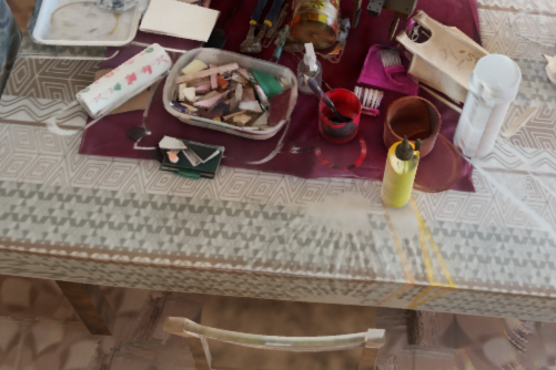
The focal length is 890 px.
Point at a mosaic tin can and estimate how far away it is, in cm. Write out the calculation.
Pixel: (316, 8)
Edges: (294, 9), (337, 17)
Size in the image = sqrt((337 - 294)^2 + (17 - 9)^2) = 44 px
True size: about 10.4 cm
Depth = focal length * true size / size in the image = 890 * 10.4 / 44 = 210.4 cm
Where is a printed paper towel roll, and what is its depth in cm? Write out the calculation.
Pixel: (154, 63)
Edges: (83, 107), (166, 53)
Size in the image = sqrt((166 - 83)^2 + (107 - 53)^2) = 99 px
True size: about 22.3 cm
Depth = focal length * true size / size in the image = 890 * 22.3 / 99 = 200.5 cm
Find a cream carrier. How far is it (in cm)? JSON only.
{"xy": [454, 69], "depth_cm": 211.3}
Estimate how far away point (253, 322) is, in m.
2.191
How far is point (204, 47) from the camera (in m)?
2.124
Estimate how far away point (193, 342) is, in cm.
194.7
